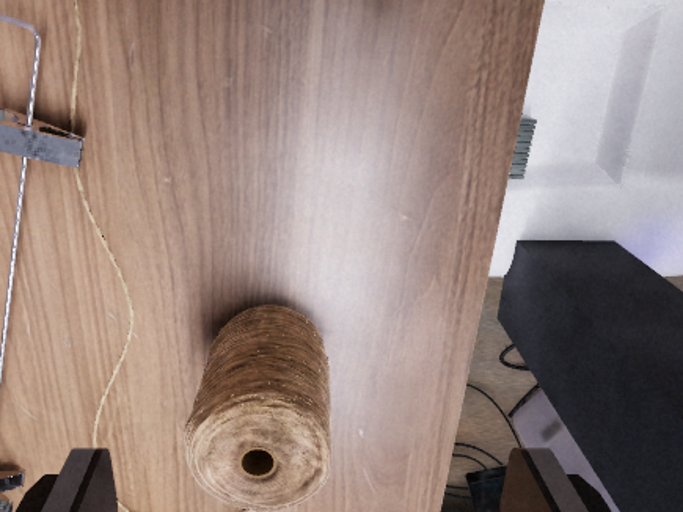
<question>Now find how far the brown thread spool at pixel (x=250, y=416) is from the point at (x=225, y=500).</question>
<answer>approx. 5.1cm</answer>
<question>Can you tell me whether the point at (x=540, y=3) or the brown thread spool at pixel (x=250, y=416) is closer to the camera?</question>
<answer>the brown thread spool at pixel (x=250, y=416)</answer>
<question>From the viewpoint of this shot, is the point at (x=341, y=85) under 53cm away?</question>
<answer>yes</answer>
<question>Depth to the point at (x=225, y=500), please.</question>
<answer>approx. 27.9cm</answer>
